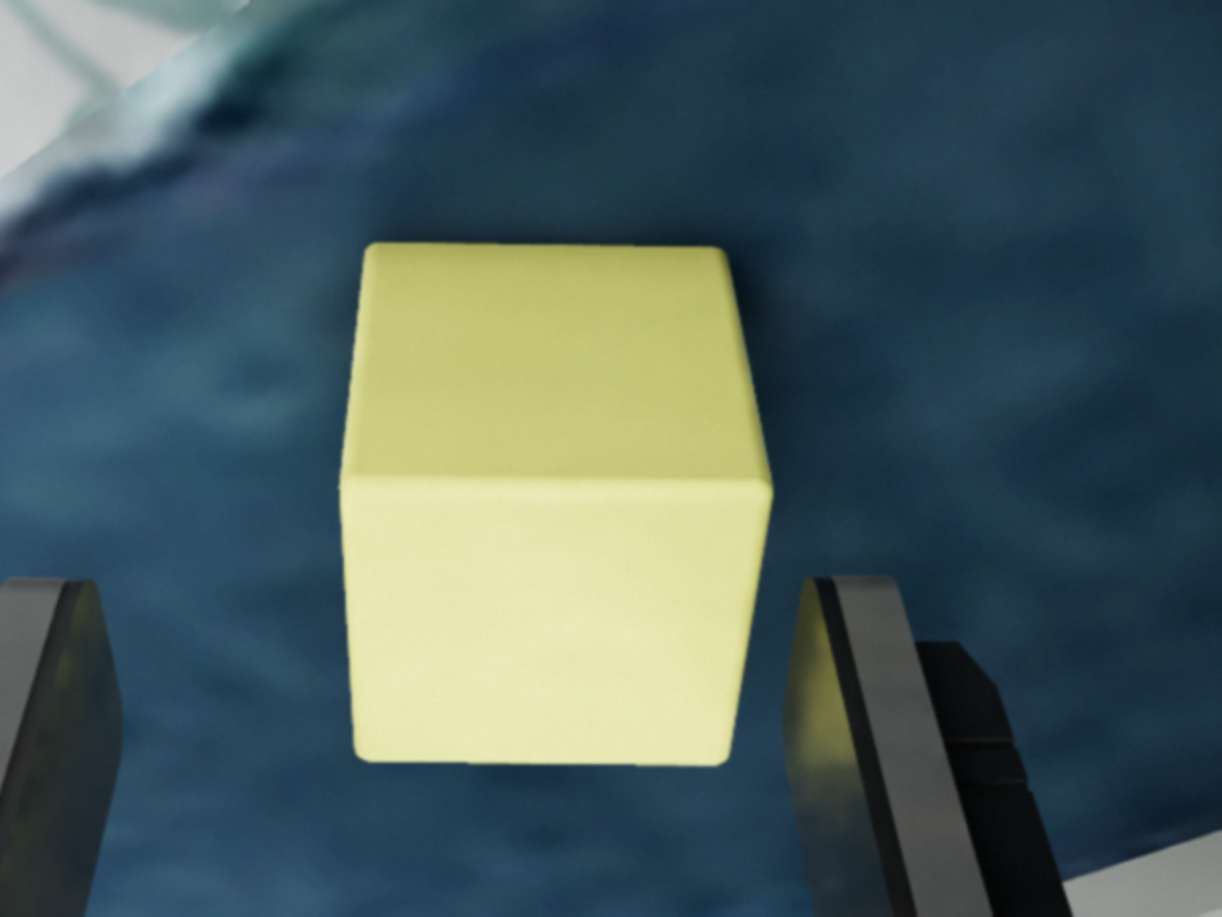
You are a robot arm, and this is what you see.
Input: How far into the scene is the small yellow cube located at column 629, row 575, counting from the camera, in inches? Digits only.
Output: 5.2
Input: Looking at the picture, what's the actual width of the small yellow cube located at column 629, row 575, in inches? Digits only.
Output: 1.3
